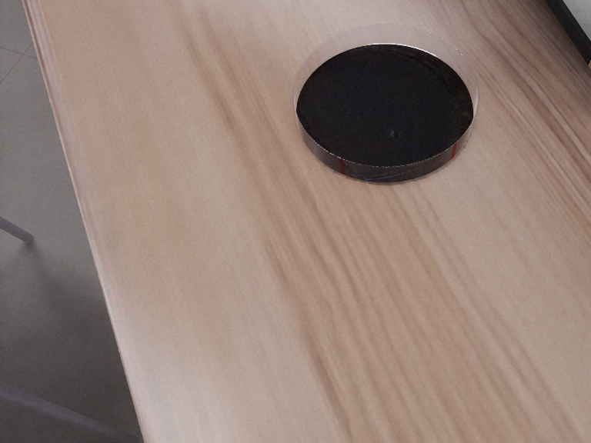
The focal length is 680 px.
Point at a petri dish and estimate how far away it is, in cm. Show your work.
Position in the image: (372, 128)
Edges: (292, 104), (479, 104)
Size in pixels = 479 - 292 = 187 px
Actual size ≈ 9.0 cm
Depth = focal length · actual size / size in pixels = 680 · 9.0 / 187 = 32.7 cm
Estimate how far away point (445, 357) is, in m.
0.266
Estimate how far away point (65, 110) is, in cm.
34.4
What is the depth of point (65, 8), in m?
0.382
